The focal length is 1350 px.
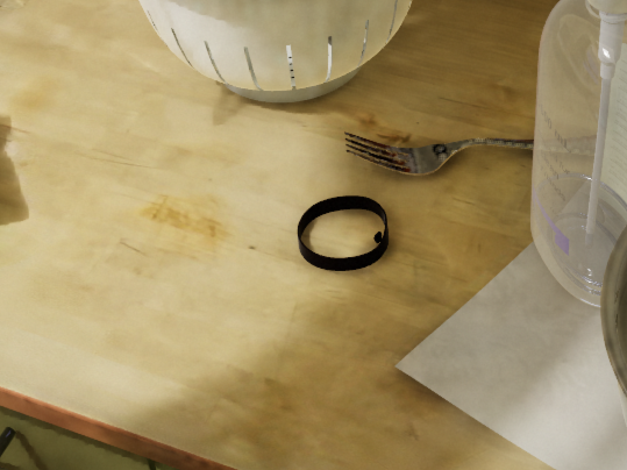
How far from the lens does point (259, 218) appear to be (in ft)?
3.054

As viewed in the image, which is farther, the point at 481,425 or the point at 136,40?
the point at 136,40

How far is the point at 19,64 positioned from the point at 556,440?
529mm

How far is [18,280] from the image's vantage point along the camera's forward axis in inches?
35.85

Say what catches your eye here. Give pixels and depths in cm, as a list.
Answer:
- utensil (421, 161): 95.0 cm
- white plastic colander (299, 4): 88.1 cm
- black band (382, 249): 89.4 cm

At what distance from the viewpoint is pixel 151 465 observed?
0.921 meters

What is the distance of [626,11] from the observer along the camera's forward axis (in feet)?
2.349

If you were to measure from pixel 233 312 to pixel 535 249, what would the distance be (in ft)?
0.668

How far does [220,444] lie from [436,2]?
1.427 feet

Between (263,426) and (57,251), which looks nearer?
(263,426)

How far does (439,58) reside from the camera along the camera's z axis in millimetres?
1027

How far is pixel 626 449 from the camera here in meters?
0.780

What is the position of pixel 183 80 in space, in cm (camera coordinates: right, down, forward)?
(-10.0, -11.8, 103.4)

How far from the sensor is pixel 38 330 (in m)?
0.880

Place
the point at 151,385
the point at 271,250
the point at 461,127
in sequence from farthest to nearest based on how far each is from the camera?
the point at 461,127
the point at 271,250
the point at 151,385

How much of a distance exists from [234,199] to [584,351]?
0.883ft

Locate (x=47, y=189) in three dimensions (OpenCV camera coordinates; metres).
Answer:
(-0.191, -0.033, 0.967)

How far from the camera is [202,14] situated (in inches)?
35.37
